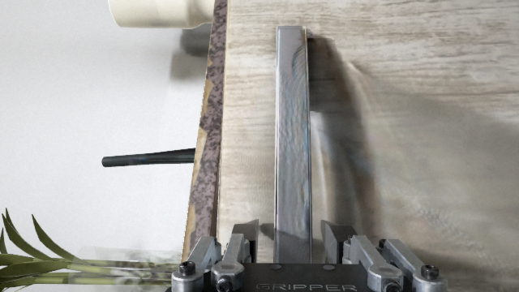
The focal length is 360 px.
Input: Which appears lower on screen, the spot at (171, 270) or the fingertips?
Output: The spot at (171, 270).
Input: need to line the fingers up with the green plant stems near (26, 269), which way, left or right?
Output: Left.
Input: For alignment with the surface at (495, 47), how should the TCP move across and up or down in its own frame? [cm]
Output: 15.4 cm to the right / 11.9 cm up.
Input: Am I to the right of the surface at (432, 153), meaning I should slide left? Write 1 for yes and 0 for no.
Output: 0
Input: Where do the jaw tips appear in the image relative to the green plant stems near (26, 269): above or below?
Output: Above.
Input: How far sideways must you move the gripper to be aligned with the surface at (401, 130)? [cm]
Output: 7.8 cm to the right.
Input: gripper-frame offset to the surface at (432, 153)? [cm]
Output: 9.7 cm to the right / 4.3 cm up / 1.9 cm forward.
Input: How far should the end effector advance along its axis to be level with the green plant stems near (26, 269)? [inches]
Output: 9.3 in.
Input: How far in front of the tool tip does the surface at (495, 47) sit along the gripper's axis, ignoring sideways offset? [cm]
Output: 5.2 cm.
